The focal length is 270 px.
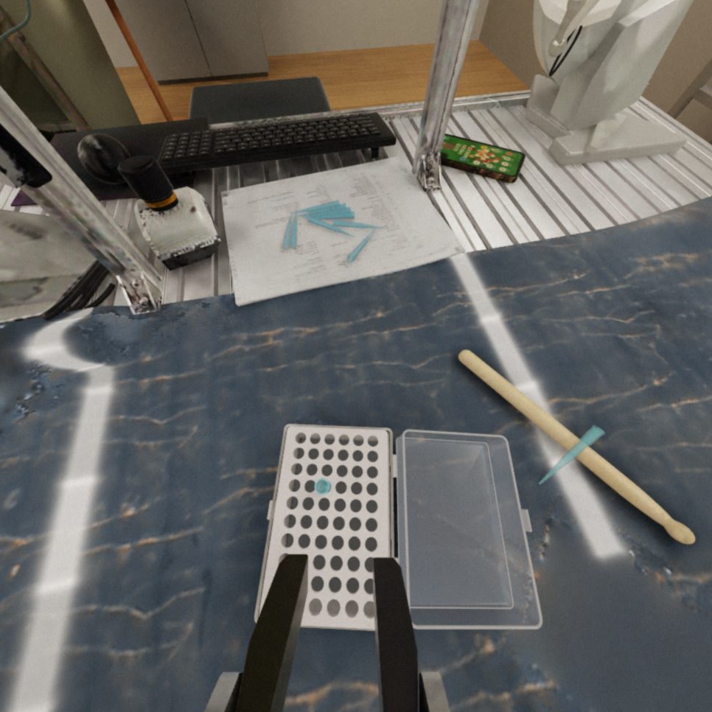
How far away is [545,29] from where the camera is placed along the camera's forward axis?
418mm

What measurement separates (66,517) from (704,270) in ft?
2.444

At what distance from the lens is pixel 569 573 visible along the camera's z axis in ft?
0.671

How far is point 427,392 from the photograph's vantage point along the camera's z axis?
27.2cm

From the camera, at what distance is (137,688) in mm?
180

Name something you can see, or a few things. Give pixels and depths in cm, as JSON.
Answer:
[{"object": "black keyboard", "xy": [273, 138], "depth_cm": 43.4}, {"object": "smartphone", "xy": [452, 146], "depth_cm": 45.7}, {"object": "printed paper sheet", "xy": [273, 203], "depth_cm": 40.4}, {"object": "wooden stick", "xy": [605, 473], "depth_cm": 22.4}, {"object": "black computer mouse", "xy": [106, 155], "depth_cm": 39.1}]

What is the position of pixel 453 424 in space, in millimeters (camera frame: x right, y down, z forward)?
(95, 67, 257)

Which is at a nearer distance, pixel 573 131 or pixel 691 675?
pixel 691 675

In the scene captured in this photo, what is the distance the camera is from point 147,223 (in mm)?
307

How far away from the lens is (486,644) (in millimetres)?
187

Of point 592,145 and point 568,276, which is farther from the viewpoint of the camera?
point 592,145

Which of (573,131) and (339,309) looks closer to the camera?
(339,309)

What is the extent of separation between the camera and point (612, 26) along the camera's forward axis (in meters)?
0.369

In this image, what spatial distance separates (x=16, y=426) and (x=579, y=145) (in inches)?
32.32

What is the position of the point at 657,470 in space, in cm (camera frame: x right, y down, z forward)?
(27.3, 10.4, 23.7)

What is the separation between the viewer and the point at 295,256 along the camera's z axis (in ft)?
1.167

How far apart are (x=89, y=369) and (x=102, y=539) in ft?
0.551

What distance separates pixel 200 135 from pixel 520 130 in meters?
0.562
